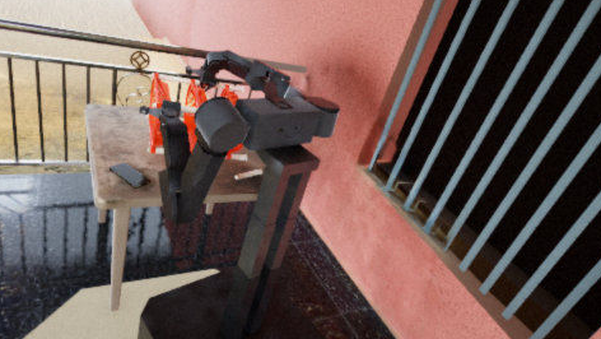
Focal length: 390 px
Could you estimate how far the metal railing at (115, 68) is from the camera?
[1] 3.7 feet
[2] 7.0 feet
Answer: 2
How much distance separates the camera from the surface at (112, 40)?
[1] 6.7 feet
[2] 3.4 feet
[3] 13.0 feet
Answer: 1
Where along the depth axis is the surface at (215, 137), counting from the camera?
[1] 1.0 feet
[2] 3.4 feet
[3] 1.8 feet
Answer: 2
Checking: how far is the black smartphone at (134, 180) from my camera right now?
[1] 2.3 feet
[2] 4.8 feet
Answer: 2
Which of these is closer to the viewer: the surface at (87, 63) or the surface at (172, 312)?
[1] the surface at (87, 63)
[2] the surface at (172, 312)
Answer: 2
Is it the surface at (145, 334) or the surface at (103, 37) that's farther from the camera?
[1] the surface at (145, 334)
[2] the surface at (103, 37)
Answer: 2
